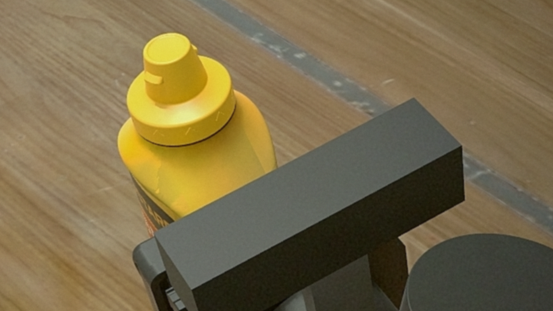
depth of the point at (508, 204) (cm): 75.5
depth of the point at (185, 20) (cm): 86.8
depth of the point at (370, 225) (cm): 36.7
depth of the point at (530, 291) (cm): 34.1
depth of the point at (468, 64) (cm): 86.0
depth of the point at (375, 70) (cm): 84.5
